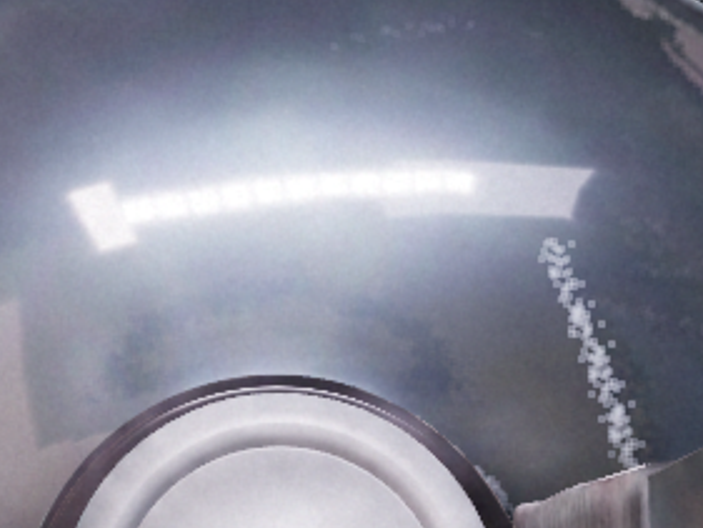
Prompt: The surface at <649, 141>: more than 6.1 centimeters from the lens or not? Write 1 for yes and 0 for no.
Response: 1

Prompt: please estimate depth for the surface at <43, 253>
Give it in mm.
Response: 127

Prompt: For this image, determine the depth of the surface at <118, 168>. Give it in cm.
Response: 13

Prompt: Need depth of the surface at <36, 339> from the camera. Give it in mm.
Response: 125

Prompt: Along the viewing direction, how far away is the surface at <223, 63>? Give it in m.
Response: 0.13

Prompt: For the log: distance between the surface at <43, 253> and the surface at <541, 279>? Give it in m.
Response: 0.03

